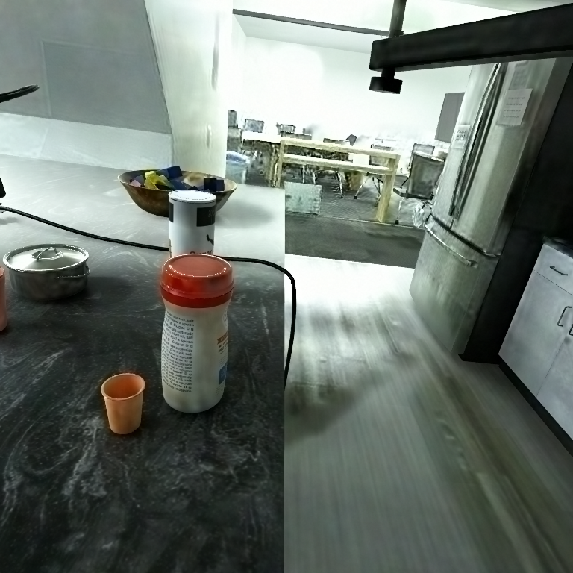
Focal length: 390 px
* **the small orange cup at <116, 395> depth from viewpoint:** 42.5 centimeters
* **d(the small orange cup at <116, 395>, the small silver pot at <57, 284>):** 29.8 centimeters
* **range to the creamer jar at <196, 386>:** 43.0 centimeters
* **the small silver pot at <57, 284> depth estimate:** 62.7 centimeters
